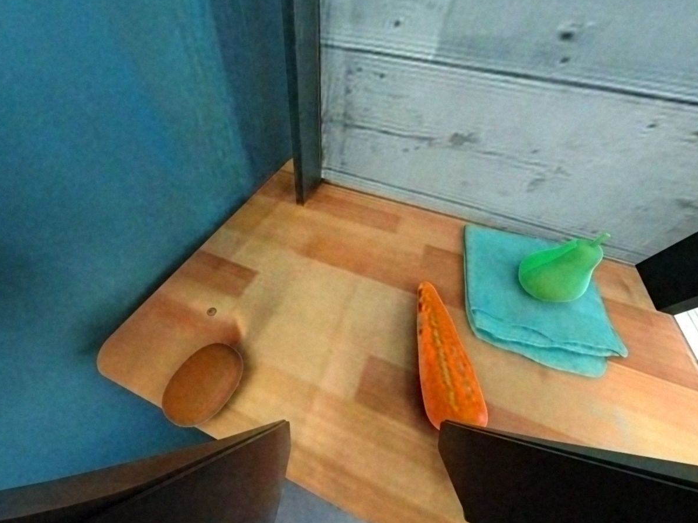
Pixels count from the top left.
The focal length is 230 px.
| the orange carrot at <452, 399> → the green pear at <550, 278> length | 11.5 centimetres. |
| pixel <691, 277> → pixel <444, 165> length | 20.1 centimetres. |
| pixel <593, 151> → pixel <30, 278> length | 36.3 centimetres. |
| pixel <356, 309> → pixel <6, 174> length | 19.3 centimetres. |
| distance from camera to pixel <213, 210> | 21.8 centimetres. |
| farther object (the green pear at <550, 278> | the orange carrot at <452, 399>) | The green pear. |
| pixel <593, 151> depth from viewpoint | 17.6 centimetres. |
